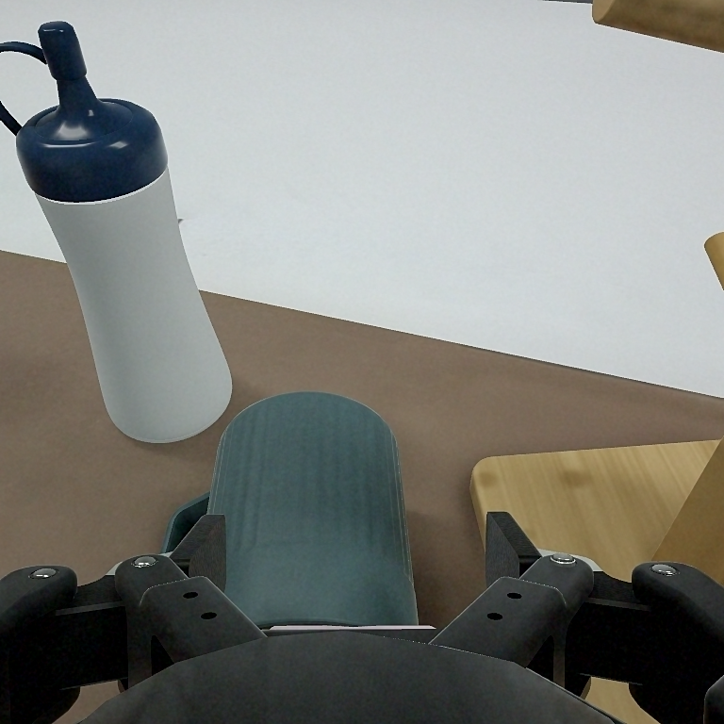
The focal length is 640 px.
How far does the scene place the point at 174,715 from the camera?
1.84 inches

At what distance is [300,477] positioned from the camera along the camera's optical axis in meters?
0.23

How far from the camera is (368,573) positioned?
0.679ft

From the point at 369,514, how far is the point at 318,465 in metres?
0.03

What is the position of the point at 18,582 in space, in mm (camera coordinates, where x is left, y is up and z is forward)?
(66, -42, 123)

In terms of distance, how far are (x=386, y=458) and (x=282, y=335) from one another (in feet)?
0.57

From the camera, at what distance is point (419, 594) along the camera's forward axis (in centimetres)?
28.0

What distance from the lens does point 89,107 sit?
0.803 feet

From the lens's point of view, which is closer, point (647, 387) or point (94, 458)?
point (94, 458)

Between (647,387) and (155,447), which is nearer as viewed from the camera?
(155,447)

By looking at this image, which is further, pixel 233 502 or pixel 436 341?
pixel 436 341

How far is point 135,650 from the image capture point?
0.12m

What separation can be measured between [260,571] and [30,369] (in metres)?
0.26

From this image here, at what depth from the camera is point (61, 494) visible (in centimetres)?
32.1

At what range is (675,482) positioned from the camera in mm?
303

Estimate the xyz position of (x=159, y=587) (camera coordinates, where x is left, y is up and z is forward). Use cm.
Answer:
(3.5, -3.9, 11.1)

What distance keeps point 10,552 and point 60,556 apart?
0.079ft
